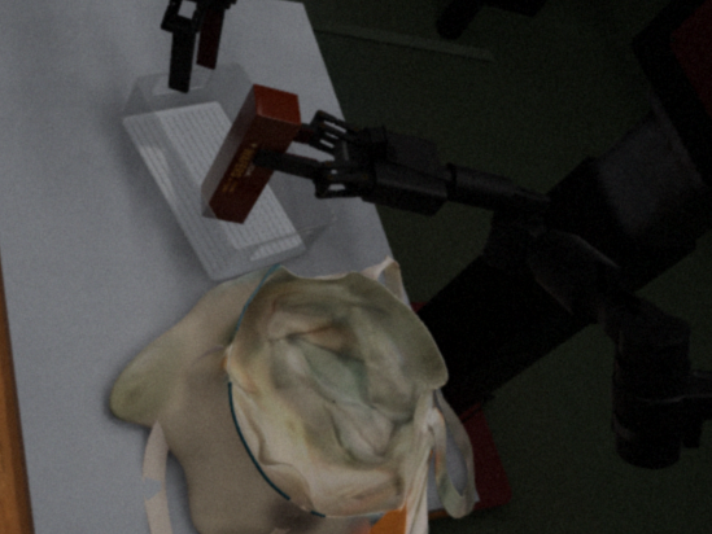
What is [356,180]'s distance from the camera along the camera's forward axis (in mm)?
1014

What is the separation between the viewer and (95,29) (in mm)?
1159

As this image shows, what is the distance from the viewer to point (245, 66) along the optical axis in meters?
1.26

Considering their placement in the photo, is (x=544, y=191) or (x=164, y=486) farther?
(x=544, y=191)

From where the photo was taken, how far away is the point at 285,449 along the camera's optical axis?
96.0cm

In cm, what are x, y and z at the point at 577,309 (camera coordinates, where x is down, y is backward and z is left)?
(4.6, -98.4, -24.0)

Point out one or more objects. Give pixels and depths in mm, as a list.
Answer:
- long brown box (234, 192): 1037 mm
- cream cloth bag (363, 512): 899 mm

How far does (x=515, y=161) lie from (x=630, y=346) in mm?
1722

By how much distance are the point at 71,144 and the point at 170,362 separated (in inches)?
12.29

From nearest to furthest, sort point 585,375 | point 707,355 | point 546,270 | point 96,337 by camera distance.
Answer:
point 96,337
point 546,270
point 585,375
point 707,355

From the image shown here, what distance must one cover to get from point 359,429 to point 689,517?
1427mm

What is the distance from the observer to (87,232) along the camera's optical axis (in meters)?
1.00

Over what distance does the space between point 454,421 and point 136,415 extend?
0.40 m

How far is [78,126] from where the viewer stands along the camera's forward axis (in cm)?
106.6

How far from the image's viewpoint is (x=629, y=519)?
2.05m

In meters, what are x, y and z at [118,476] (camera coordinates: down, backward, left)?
(0.203, -0.872, 0.230)

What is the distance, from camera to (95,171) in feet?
3.42

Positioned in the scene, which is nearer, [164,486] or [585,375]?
[164,486]
